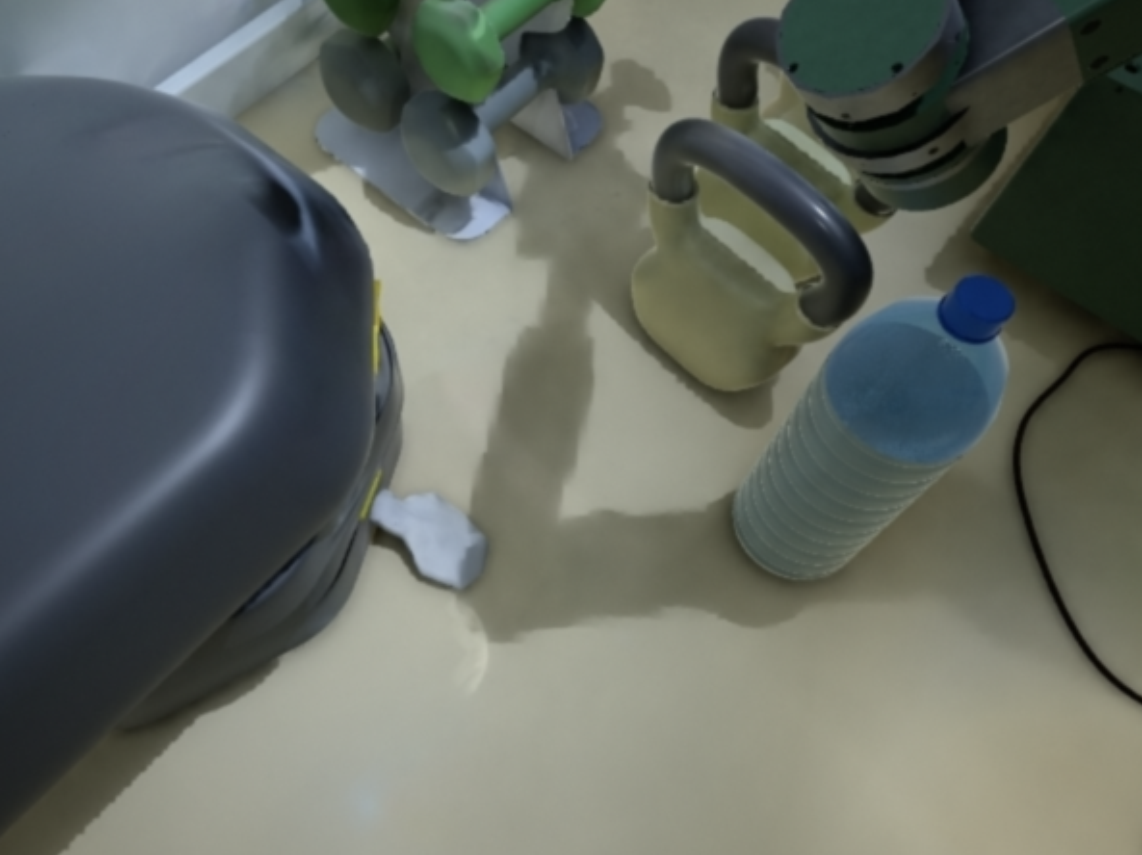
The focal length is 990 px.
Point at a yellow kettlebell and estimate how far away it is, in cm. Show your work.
Pixel: (725, 341)
Opposite edges: (650, 179), (814, 342)
Size in the image = sqrt((814 - 650)**2 + (342 - 179)**2) = 231 px
Actual size ~ 17.6 cm
Depth = focal length * actual size / size in the image = 990 * 17.6 / 231 = 75.4 cm
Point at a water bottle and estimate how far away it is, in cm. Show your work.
Pixel: (844, 430)
Opposite edges: (822, 366), (935, 479)
Size in the image = sqrt((935 - 822)**2 + (479 - 366)**2) = 160 px
Actual size ~ 9.4 cm
Depth = focal length * actual size / size in the image = 990 * 9.4 / 160 = 58.2 cm
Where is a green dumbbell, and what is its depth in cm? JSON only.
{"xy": [474, 52], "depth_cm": 74.2}
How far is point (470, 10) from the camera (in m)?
0.735
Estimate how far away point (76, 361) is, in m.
0.538
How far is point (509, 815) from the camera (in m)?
0.672
